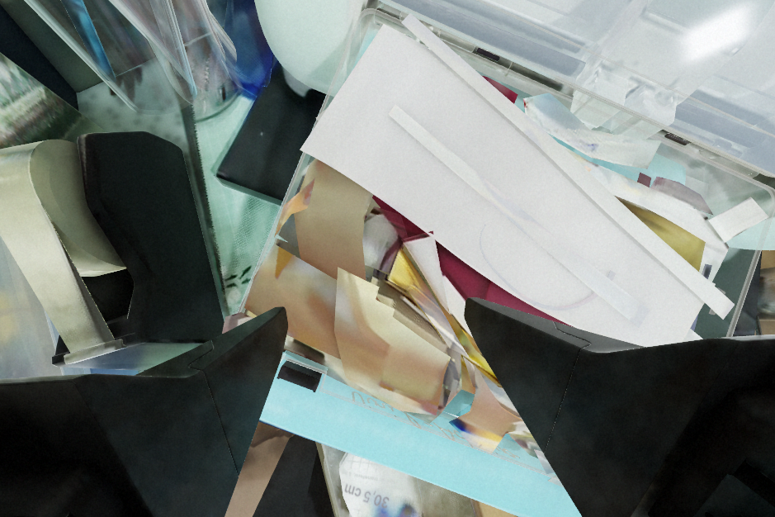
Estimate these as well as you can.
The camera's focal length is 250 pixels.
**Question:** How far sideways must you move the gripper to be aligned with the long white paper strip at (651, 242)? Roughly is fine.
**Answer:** 20cm right or so.

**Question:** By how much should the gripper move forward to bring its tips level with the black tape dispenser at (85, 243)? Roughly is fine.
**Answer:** Roughly 6cm.

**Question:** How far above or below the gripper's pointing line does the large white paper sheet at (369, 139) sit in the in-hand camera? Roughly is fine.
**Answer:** That's 8cm up, gripper frame.

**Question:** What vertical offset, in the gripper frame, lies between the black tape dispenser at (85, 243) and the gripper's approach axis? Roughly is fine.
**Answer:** Nudge it 2cm up.

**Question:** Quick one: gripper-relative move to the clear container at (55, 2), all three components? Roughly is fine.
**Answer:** Travel 20cm left, 17cm up and 13cm forward.

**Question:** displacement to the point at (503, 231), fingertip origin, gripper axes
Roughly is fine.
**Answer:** 9cm right, 2cm up and 7cm forward in the gripper frame.

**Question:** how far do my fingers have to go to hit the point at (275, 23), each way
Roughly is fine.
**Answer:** The point at (275, 23) is 7cm left, 17cm up and 16cm forward.

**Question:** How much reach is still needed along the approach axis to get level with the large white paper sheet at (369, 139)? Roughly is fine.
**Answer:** 9cm ahead.

